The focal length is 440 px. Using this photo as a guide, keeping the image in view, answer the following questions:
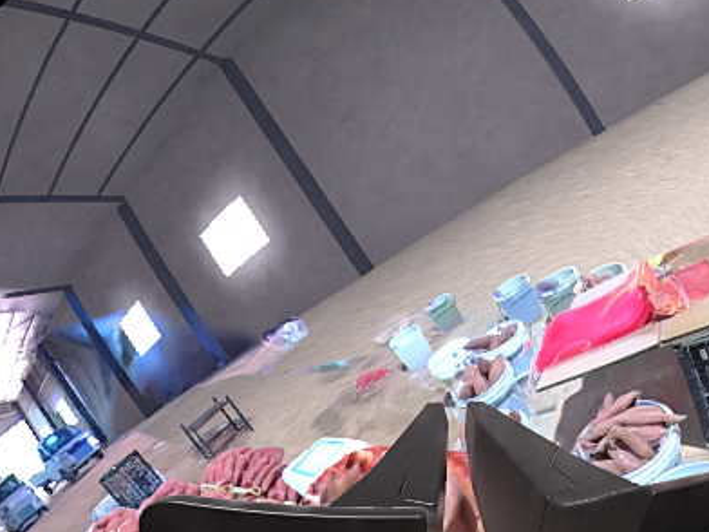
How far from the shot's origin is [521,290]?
1858 mm

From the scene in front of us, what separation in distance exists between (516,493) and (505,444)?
11 millimetres

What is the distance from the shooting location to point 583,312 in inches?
38.20

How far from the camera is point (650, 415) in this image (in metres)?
0.587

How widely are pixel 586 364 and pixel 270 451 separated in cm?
151.4

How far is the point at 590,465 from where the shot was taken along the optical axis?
0.057m

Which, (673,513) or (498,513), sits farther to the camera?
(498,513)

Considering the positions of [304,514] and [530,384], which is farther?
[530,384]

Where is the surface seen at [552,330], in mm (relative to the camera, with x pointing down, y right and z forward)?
(156, 496, 1005)

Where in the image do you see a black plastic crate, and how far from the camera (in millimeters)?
(695, 368), 597 millimeters

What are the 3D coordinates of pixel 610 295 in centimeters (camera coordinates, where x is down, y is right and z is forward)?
(6.0, 59.5, 89.3)

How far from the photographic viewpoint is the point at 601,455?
2.105ft

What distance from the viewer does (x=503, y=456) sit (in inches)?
2.67

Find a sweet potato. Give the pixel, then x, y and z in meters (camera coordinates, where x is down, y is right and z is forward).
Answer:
(648, 415), at (0.247, 0.498, 0.589)

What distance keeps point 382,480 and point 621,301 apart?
89.0cm

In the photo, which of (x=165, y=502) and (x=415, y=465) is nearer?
(x=165, y=502)

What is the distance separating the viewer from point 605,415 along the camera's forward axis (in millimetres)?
685

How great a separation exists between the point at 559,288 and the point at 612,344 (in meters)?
0.816

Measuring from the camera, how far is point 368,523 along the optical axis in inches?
1.23
